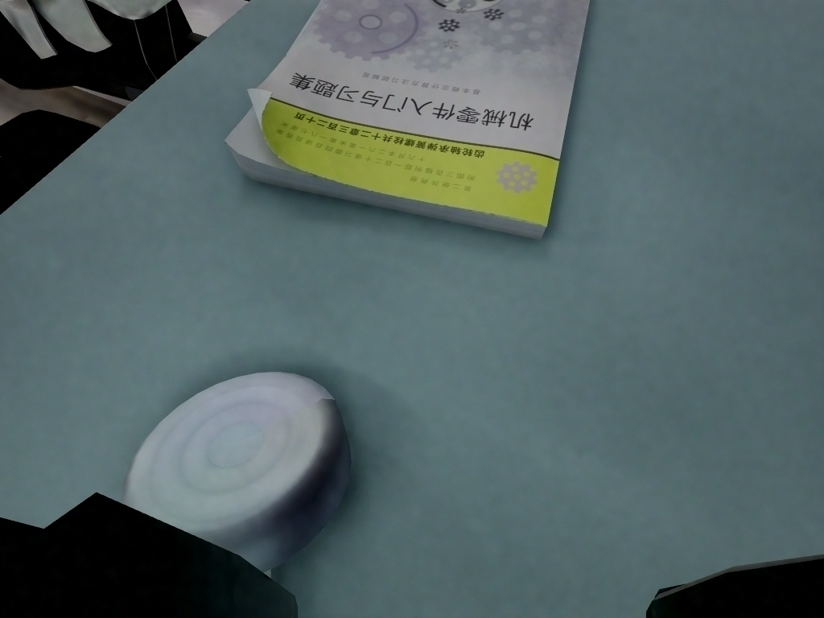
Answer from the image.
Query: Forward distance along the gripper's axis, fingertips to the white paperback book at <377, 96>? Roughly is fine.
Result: 0.22 m
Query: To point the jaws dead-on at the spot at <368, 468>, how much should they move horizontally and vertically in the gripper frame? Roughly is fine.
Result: Left: 0.03 m; down: 0.04 m
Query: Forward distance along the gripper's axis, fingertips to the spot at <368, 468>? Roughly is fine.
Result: 0.12 m
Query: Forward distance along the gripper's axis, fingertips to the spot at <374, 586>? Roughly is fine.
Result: 0.10 m
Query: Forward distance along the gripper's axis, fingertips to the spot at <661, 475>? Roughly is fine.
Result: 0.12 m
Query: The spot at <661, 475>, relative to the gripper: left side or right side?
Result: Right
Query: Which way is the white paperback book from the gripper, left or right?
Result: Left
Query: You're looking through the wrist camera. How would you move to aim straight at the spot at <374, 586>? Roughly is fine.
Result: Left: 0.02 m; down: 0.08 m
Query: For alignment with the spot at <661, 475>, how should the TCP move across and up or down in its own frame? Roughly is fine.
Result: Right: 0.10 m; down: 0.04 m
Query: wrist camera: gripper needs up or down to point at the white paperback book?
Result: Up
